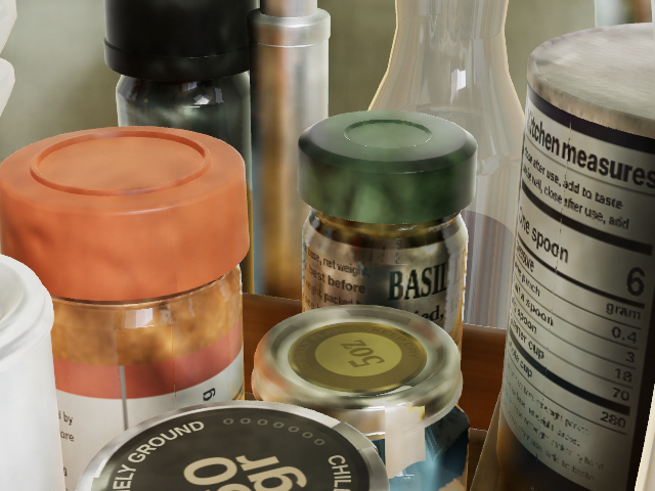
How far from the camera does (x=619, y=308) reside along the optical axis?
23.6cm

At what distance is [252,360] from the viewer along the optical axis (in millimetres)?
384

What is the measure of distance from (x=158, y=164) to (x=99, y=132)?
0.024 m

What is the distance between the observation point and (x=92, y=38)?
0.448 meters

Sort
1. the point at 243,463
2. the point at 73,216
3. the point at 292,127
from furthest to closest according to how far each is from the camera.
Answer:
the point at 292,127
the point at 73,216
the point at 243,463

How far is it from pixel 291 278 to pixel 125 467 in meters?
0.176

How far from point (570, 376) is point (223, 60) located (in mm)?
162

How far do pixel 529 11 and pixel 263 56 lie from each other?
98 mm

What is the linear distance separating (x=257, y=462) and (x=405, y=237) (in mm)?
107

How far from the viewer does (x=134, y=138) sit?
0.939ft

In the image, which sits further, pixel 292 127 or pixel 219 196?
pixel 292 127

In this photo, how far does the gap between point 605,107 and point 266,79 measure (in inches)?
5.94

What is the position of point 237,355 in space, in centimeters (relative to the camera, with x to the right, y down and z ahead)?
(-2.1, 2.6, 28.4)

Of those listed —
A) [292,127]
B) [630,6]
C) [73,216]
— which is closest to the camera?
[73,216]

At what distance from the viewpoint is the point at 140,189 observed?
9.97 inches

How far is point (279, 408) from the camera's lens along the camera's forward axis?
0.227 m

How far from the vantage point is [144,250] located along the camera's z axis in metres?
0.250

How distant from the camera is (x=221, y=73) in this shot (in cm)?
36.3

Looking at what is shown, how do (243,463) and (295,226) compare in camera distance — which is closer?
(243,463)

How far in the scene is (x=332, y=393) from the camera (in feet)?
0.821

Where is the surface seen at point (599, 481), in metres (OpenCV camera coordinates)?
(0.058, 0.050, 0.253)

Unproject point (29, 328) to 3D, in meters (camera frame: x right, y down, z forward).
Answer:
(-0.052, 0.015, 0.210)
